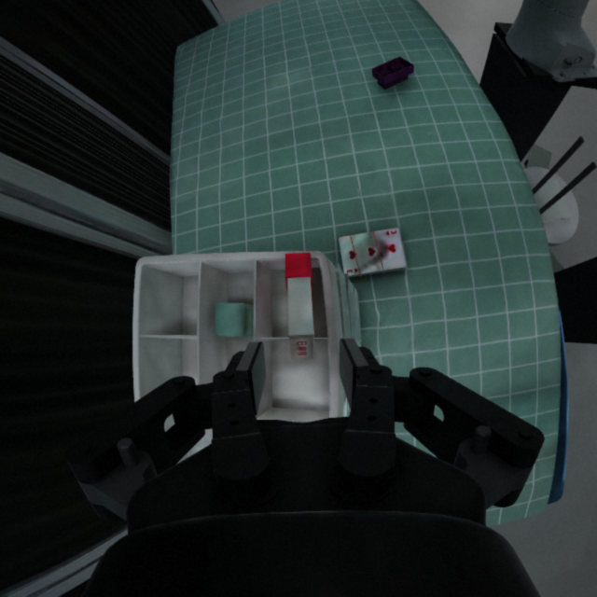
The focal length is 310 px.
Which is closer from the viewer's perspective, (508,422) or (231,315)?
(508,422)

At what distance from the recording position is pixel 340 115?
445mm

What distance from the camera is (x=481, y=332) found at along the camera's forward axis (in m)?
0.360

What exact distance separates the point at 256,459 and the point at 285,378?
18.4 centimetres

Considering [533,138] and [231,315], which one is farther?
[533,138]

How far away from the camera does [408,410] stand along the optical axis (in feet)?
0.346

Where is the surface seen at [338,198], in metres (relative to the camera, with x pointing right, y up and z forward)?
(0.058, 0.148, 0.434)

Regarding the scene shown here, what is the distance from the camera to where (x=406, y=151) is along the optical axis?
1.345 ft

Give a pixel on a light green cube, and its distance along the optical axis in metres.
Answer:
(229,313), 0.229 metres

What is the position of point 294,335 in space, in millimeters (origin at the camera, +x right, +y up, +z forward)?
(-2, -21, 175)

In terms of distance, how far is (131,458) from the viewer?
69 millimetres

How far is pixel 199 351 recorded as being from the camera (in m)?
0.214

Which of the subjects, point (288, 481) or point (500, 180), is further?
point (500, 180)

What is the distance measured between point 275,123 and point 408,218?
11.20 inches

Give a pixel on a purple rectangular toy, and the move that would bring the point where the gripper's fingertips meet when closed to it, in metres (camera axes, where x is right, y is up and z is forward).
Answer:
[387,73], offset (0.150, 0.415, 0.255)

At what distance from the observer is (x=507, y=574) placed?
0.018m

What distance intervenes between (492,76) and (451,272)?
1.763 feet

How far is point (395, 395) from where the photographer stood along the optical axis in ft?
0.348

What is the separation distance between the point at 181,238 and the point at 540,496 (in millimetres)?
742
